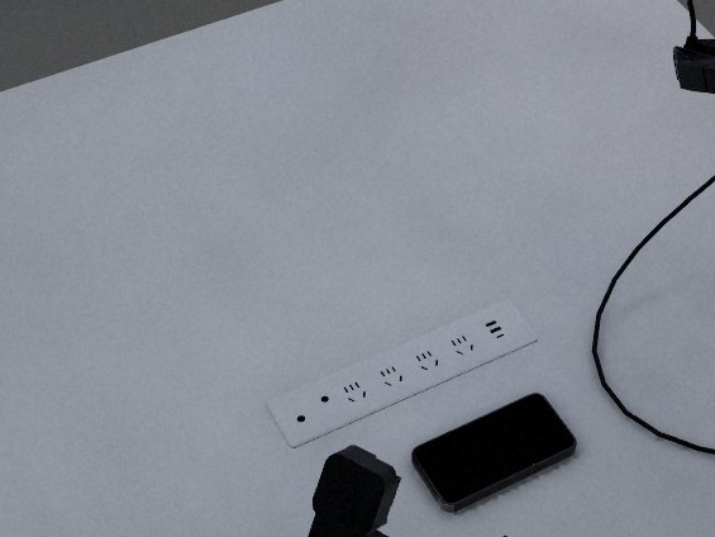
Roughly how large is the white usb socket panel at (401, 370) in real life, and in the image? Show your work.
Actual size ≈ 28.5 cm
Edges: (277, 426), (522, 317)
Size in pixels = √((522 - 277)² + (426 - 317)²) = 268 px
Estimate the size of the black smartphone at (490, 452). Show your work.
Actual size ≈ 15.4 cm
Edges: (425, 484), (560, 419)
Size in pixels = √((560 - 425)² + (484 - 419)²) = 150 px
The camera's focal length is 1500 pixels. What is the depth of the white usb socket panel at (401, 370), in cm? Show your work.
Distance = focal length · actual size / size in pixels = 1500 · 28.5 / 268 = 159.5 cm
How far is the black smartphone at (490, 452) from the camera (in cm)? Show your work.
Distance = focal length · actual size / size in pixels = 1500 · 15.4 / 150 = 154.0 cm
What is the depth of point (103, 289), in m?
1.606
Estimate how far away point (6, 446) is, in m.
1.467
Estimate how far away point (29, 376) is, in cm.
152.4
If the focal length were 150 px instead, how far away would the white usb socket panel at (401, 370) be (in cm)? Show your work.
Distance = focal length · actual size / size in pixels = 150 · 28.5 / 268 = 16.0 cm
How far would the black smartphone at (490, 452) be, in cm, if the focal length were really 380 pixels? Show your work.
Distance = focal length · actual size / size in pixels = 380 · 15.4 / 150 = 39.0 cm
